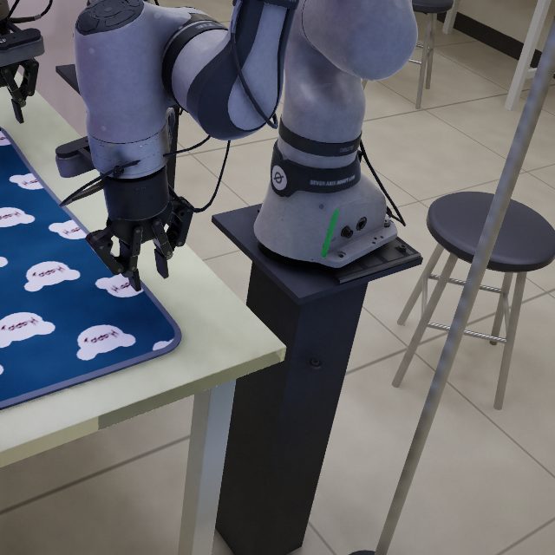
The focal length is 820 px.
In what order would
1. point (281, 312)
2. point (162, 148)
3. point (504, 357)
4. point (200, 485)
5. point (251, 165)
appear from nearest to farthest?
1. point (162, 148)
2. point (200, 485)
3. point (281, 312)
4. point (504, 357)
5. point (251, 165)

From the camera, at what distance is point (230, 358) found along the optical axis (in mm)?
1007

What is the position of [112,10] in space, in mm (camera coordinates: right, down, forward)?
(-164, -265, 811)

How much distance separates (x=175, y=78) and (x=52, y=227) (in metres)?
0.418

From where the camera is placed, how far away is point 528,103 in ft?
3.375

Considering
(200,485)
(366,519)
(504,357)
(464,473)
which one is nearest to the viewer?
(200,485)

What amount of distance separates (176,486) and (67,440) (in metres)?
0.915

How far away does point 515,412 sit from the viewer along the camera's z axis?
210.6cm

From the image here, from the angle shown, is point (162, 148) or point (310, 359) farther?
point (310, 359)

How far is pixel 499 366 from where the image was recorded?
7.378 feet

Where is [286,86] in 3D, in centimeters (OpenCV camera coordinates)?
(1.2, -25.1, 107.0)

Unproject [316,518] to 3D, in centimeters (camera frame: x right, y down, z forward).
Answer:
(8.3, 51.6, 174.9)

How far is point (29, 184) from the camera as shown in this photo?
4.141 ft

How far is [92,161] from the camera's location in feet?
3.092

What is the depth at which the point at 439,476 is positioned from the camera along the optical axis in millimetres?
1893

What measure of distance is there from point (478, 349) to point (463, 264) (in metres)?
0.427

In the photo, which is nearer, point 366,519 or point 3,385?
point 3,385

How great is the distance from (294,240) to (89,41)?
443mm

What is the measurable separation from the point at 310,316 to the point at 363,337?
3.425 feet

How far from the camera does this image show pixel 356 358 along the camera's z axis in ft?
7.198

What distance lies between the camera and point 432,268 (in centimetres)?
217.8

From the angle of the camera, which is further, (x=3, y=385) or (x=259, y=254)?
(x=259, y=254)

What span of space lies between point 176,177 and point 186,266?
1.747m
